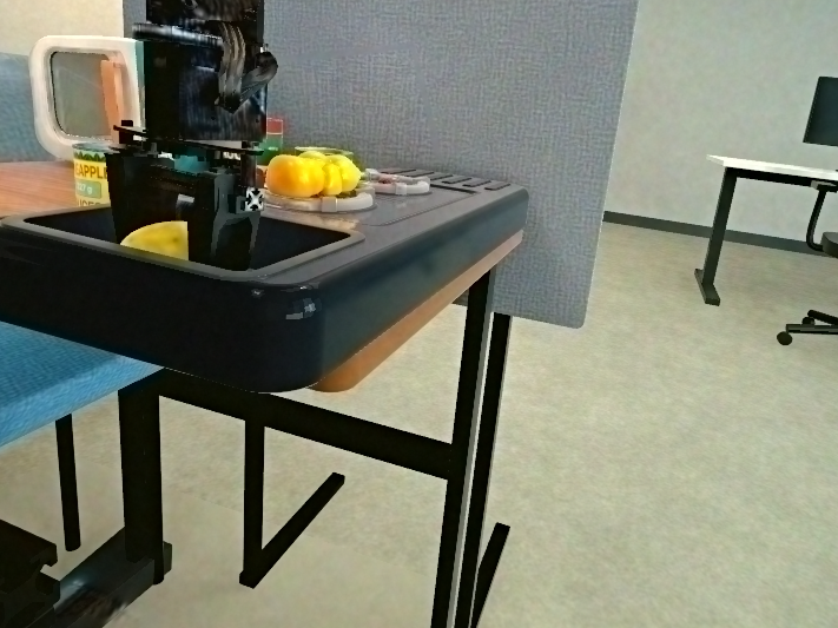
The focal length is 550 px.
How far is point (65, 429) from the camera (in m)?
0.89
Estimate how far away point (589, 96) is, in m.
0.61
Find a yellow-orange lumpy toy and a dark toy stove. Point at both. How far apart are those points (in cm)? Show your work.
Yellow-orange lumpy toy: at (308, 178), depth ≈ 36.4 cm
Dark toy stove: at (419, 243), depth ≈ 31.8 cm
Gap across the image ≈ 9.0 cm
Depth gap = 36.4 − 31.8 = 4.6 cm
Distance = √(gap across the image² + depth gap²) = √(9.0² + 4.6²) = 10.1 cm
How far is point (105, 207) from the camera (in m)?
0.30
